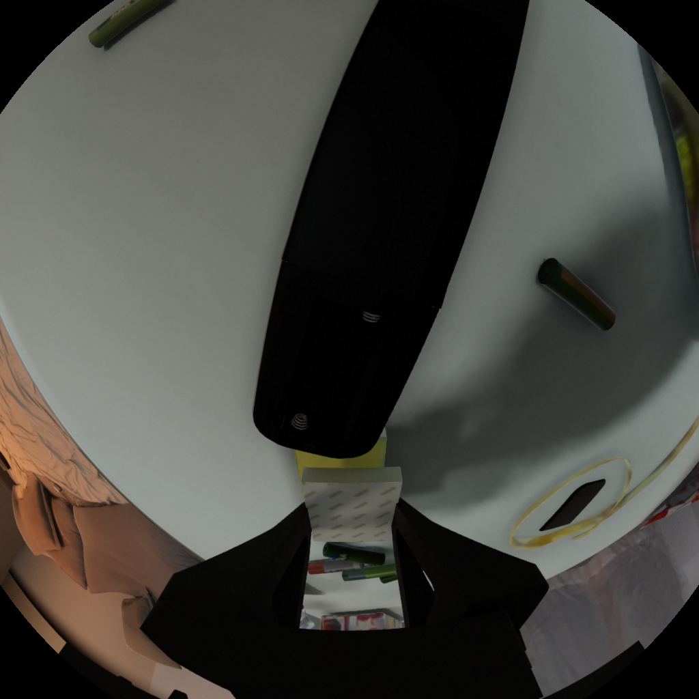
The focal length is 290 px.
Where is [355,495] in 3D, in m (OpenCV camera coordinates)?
(0.002, 0.054, 0.098)

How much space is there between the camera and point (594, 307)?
8.0 cm

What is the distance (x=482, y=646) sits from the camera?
2.7 centimetres

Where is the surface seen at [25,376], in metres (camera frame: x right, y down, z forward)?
(-1.002, 0.083, 0.488)

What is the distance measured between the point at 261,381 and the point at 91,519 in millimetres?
1448

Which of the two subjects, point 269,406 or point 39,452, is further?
point 39,452

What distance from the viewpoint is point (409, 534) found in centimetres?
7.8

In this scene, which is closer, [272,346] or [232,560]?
[232,560]

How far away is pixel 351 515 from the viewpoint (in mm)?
105

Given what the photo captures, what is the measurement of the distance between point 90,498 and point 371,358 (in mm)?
1459

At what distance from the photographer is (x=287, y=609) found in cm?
7.1

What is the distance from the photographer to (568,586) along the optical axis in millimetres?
399

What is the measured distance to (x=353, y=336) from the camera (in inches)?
3.51

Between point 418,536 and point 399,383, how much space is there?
46 millimetres

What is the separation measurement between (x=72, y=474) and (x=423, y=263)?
1.40m

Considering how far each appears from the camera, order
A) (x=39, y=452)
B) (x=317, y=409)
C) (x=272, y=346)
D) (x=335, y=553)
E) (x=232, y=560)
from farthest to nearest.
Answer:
(x=39, y=452)
(x=335, y=553)
(x=317, y=409)
(x=272, y=346)
(x=232, y=560)

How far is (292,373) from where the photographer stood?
82 millimetres
